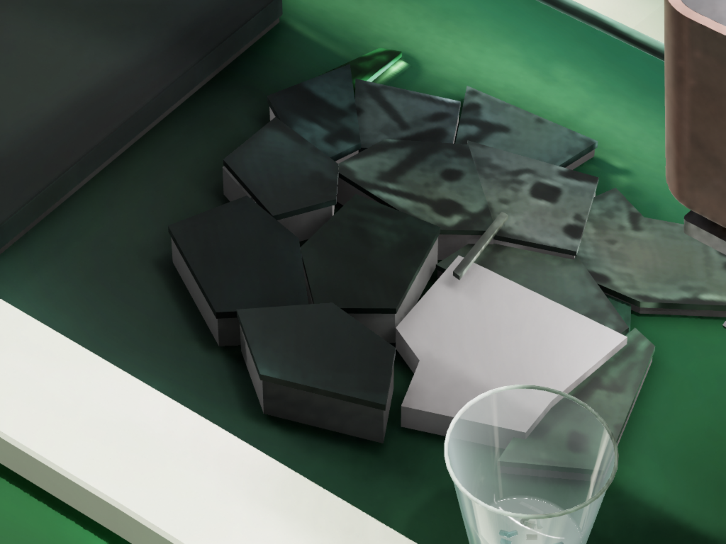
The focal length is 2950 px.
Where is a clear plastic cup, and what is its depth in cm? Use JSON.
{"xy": [535, 433], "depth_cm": 108.3}
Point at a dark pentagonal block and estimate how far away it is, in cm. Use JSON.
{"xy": [227, 241], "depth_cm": 117.4}
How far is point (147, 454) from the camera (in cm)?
110.5
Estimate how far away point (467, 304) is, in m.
1.159
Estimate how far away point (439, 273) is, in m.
1.182
